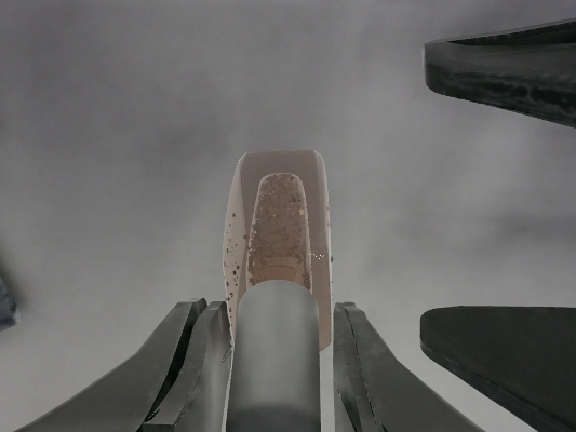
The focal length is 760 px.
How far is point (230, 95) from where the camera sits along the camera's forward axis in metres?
0.197

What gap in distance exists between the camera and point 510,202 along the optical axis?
0.213 meters

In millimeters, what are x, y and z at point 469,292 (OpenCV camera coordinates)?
(55, 23, 231)

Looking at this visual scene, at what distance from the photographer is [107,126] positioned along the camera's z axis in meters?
0.202

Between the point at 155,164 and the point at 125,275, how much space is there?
40 mm

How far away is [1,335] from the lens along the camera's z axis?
0.243 m

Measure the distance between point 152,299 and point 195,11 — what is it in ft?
0.302

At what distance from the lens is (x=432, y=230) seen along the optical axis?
219 millimetres

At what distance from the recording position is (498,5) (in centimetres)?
18.3

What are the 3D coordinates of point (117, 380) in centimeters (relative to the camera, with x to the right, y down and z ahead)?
(-2.1, 2.1, 9.5)

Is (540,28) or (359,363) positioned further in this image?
(540,28)

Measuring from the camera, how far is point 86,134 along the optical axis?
20.4 cm

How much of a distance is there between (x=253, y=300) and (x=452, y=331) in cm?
6.0

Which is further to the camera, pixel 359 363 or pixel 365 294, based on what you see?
pixel 365 294

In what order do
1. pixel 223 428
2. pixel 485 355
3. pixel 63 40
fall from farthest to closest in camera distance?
pixel 223 428 > pixel 63 40 > pixel 485 355

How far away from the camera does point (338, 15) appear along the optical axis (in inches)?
7.28
